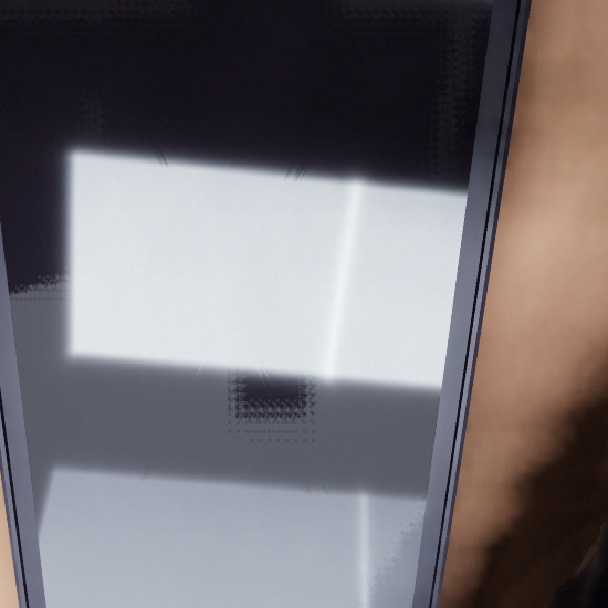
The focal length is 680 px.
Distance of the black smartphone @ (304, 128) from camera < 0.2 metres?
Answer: yes
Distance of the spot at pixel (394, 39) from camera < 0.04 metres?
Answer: no
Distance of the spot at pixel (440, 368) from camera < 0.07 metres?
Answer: no
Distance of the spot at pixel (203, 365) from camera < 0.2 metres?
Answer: yes
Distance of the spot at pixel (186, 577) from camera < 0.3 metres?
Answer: yes
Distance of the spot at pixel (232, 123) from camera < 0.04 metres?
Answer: no
